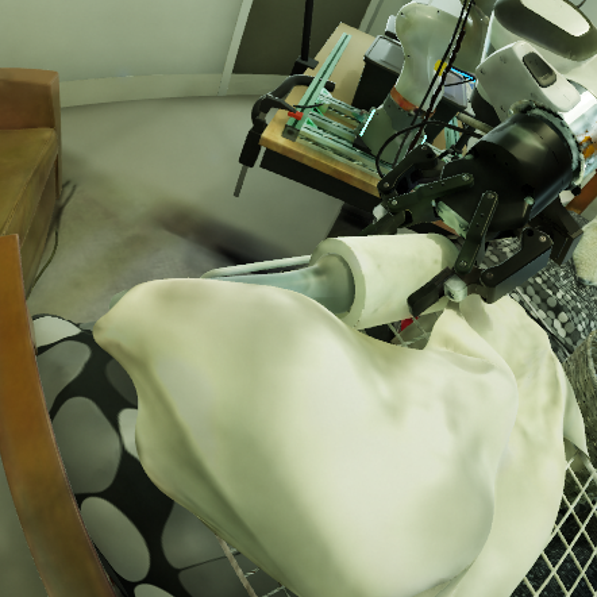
how far between the white wire shelf rack located at (227, 550) and the spot at (228, 400)
26.5 centimeters
So how far is the white cloth located at (300, 399) from the spot at (284, 374)?
1.1 centimeters
Tell me which of the spot at (301, 482) and the white wire shelf rack located at (227, 550) is more distant from the lens.
the white wire shelf rack located at (227, 550)
